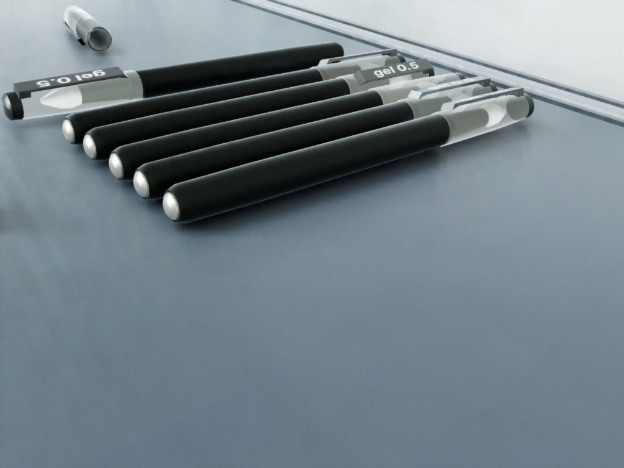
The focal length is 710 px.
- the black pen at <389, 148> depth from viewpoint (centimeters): 21.2
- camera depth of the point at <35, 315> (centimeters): 14.3
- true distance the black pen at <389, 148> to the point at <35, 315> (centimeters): 11.4
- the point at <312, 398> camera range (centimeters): 12.5
